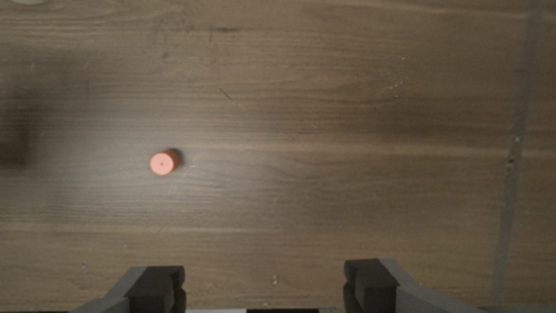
how far away is pixel x=405, y=211 from the camera in this shot
Give it in centimetres.
Answer: Around 36.2 centimetres
Distance of pixel x=27, y=11 from the lens, in centimetres?
Answer: Around 29.9 centimetres
Roughly how far is the orange cap seen at x=172, y=162 from pixel x=152, y=195 in the actual scene, in centimetres?
Answer: Around 6.0 centimetres
Is the camera more than 68 centimetres away from the orange cap seen at x=172, y=162? Yes or no?
Answer: No
